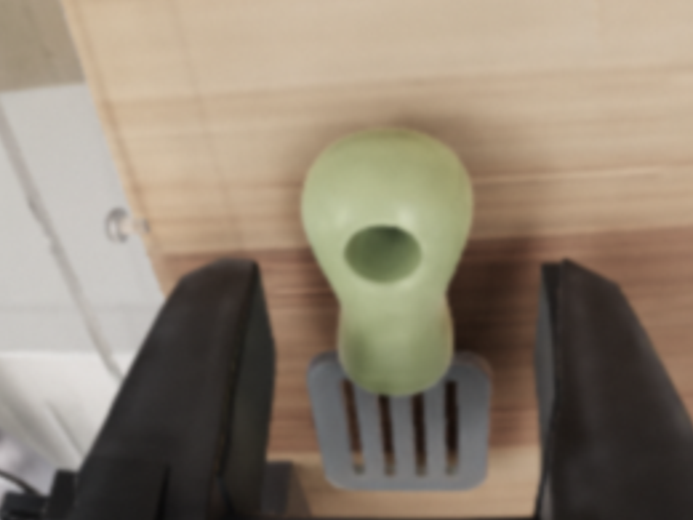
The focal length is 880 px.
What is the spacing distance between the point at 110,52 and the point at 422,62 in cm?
4.4

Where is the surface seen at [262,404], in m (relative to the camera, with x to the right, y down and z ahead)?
(-0.013, 0.021, 0.129)

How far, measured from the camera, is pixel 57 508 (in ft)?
0.336

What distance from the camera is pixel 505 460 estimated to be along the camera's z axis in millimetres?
184

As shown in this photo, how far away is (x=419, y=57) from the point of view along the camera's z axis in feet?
0.380

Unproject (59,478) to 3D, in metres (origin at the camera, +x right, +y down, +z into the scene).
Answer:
(-0.036, 0.028, 0.106)

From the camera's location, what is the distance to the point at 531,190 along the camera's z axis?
0.429 ft

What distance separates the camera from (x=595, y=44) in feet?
0.367

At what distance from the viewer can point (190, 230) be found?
0.142 meters

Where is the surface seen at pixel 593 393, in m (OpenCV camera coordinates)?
(0.030, 0.017, 0.104)

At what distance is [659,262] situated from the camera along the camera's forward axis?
14.0 cm

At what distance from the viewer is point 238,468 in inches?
4.33

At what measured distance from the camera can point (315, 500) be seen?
0.201 metres
